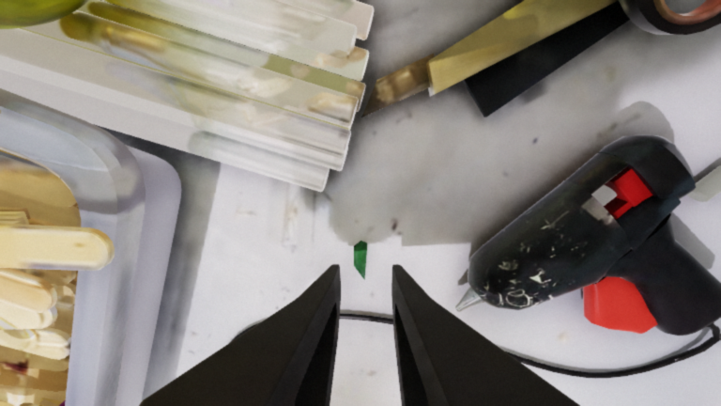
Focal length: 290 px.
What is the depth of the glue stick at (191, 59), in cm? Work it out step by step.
Real size ~ 1.1 cm
Opposite edges: (186, 77), (195, 47)
Size in the image = sqrt((195 - 186)**2 + (77 - 47)**2) = 31 px
Depth = focal length * real size / size in the image = 290 * 1.1 / 31 = 10.3 cm
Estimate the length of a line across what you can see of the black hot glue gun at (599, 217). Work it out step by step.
Real size ~ 7.5 cm
Opposite edges: (587, 319), (608, 143)
Size in the image = sqrt((608 - 587)**2 + (319 - 143)**2) = 177 px
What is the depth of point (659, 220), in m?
0.104
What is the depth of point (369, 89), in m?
0.116
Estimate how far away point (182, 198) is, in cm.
13.1
